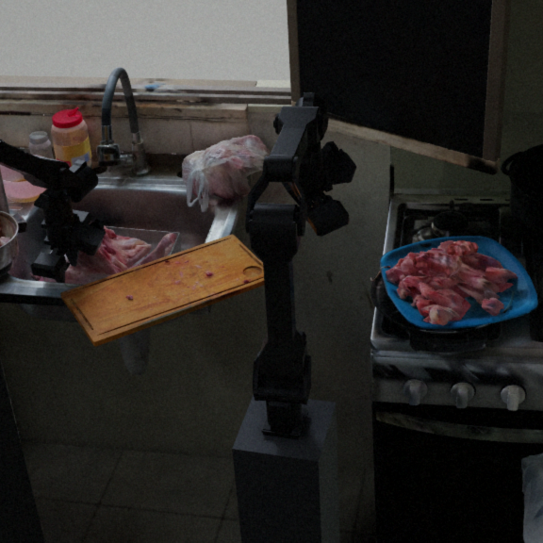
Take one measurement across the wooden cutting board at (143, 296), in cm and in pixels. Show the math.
Actual span ≈ 37.6 cm
Endpoints: (77, 319), (257, 258)
Span in the image = √((257 - 77)² + (319 - 258)²) = 190 px
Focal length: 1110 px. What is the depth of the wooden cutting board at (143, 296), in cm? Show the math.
Distance = focal length · actual span / span in the image = 1110 · 37.6 / 190 = 219.7 cm
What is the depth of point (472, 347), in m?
1.862
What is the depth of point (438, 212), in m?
2.264
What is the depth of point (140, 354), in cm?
258.7
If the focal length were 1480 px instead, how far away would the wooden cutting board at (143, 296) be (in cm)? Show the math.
Distance = focal length · actual span / span in the image = 1480 · 37.6 / 190 = 292.9 cm
